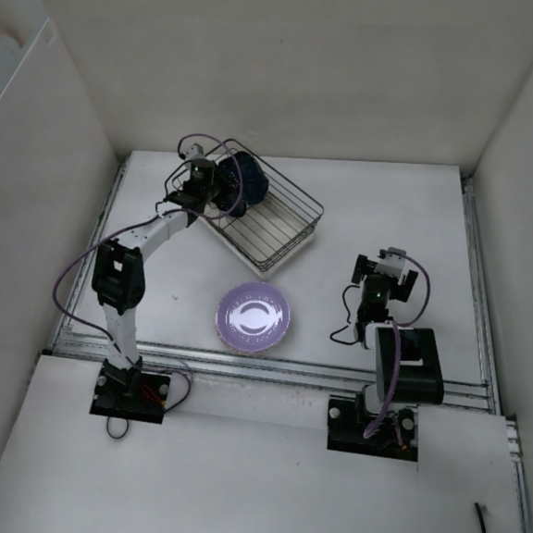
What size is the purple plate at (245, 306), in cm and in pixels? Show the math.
True size ≈ 20.0 cm
Edge pixels: (216, 316), (290, 316)
Size in pixels = 290 − 216 = 74 px
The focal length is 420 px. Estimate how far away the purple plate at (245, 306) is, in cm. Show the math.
Distance from the camera = focal length × true size / size in pixels = 420 × 20.0 / 74 = 113.5 cm
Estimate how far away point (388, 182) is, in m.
1.341
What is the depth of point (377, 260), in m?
1.217
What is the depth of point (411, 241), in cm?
123.3
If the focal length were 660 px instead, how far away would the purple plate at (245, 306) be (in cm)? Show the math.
Distance from the camera = focal length × true size / size in pixels = 660 × 20.0 / 74 = 178.4 cm
